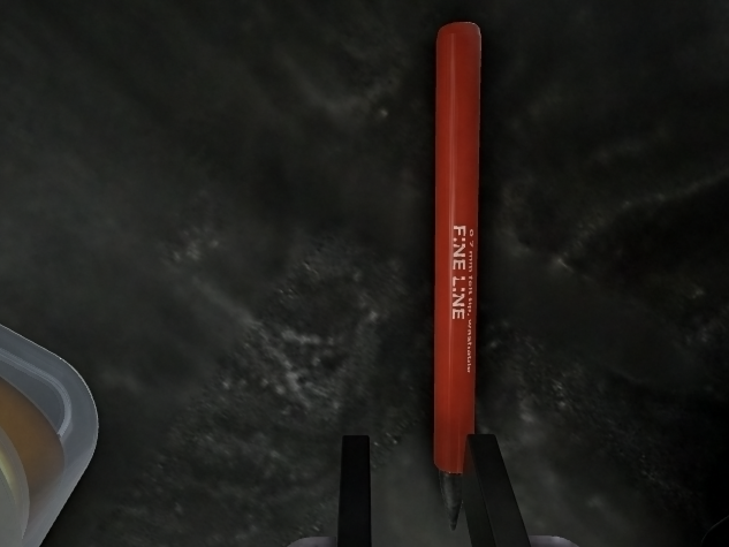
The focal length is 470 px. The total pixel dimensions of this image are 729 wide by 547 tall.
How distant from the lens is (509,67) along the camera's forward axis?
0.14 metres

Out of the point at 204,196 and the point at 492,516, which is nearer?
the point at 492,516

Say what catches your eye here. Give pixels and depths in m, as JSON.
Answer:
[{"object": "red marker", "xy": [464, 85], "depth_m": 0.124}]

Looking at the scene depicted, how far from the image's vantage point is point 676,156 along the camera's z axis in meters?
0.14

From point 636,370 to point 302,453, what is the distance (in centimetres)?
10.9

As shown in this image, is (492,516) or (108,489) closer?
(492,516)

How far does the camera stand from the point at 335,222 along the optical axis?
140 mm

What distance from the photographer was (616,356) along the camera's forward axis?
149mm

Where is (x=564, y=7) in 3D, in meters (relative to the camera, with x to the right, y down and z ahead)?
(0.057, -0.076, 0.134)

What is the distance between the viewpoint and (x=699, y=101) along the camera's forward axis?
139mm

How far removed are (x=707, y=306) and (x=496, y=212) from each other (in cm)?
7.4

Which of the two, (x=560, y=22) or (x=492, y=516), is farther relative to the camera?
(x=560, y=22)

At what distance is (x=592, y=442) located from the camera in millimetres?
153

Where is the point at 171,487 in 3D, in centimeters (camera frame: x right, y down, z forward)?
(-6.1, 6.8, 14.9)

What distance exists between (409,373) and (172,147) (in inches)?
3.82

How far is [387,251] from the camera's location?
142 millimetres

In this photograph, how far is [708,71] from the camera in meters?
0.14
